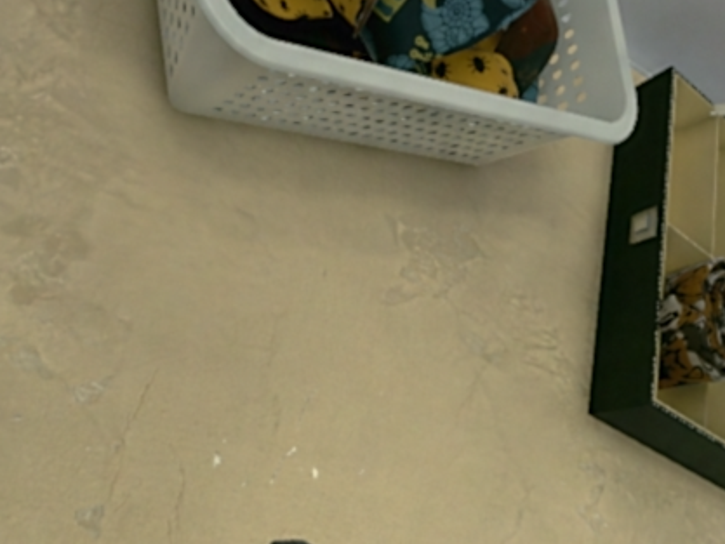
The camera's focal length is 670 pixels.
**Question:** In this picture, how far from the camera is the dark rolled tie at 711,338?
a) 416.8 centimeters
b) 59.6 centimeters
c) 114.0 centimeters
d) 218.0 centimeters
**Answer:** b

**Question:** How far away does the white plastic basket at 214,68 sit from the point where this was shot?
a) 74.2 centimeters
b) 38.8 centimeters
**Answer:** b

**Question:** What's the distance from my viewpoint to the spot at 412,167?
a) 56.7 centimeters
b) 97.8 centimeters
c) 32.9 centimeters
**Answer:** a

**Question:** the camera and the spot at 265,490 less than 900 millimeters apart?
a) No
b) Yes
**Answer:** b

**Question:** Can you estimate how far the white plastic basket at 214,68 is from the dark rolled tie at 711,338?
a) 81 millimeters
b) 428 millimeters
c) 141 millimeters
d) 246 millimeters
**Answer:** b

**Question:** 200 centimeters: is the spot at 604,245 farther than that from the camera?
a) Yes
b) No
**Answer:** b

